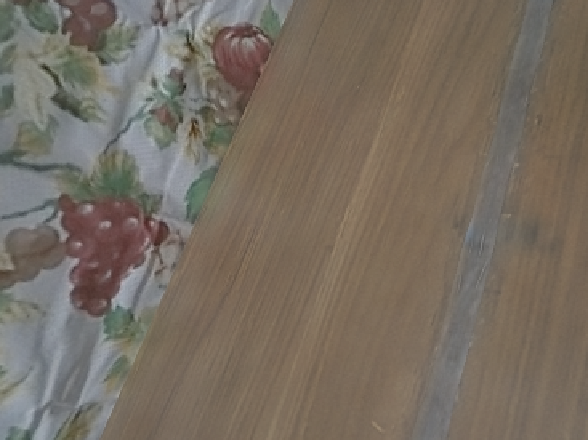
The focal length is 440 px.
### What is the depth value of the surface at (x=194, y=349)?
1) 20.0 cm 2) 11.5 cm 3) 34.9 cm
3)

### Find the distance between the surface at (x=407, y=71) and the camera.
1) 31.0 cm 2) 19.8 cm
1)

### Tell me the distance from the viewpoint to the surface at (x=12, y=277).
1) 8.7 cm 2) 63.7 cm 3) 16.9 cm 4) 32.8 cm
4)

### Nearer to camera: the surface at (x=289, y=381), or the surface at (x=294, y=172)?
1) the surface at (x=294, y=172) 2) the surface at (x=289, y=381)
2)

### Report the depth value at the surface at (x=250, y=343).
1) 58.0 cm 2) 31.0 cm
2)

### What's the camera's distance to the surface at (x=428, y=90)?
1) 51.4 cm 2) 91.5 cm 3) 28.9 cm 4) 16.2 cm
3)

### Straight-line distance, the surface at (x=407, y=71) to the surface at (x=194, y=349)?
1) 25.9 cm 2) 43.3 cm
1)

